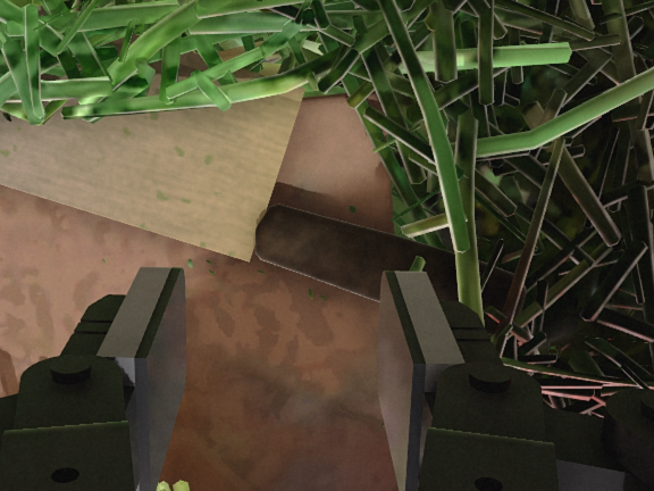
how far forward must the claw go to be level with the surface at (613,47)
A rough figure will do. Say it as you would aloud.
Answer: twenty-four centimetres
how far forward must the claw go to be level with the surface at (235,217)
A rough figure will do. Say it as you would aloud.
Answer: twenty-two centimetres
What translation, sideways and vertical only, points the jaws at the surface at (613,47)? A rough figure will do. Say it as you would aloud.
Answer: thirteen centimetres to the right / two centimetres up
